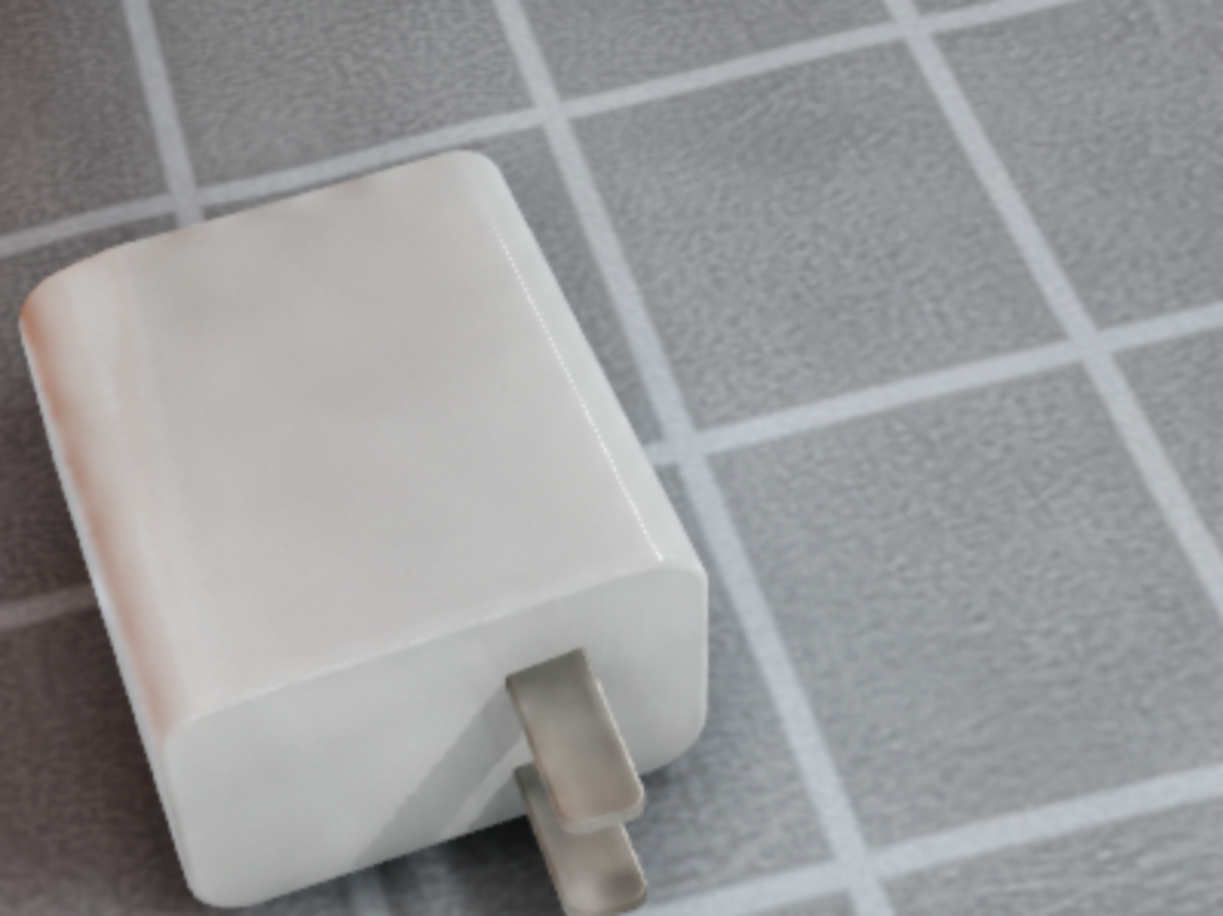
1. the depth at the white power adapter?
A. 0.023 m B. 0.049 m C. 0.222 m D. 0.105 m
C
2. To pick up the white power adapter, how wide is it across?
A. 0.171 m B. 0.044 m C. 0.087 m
B
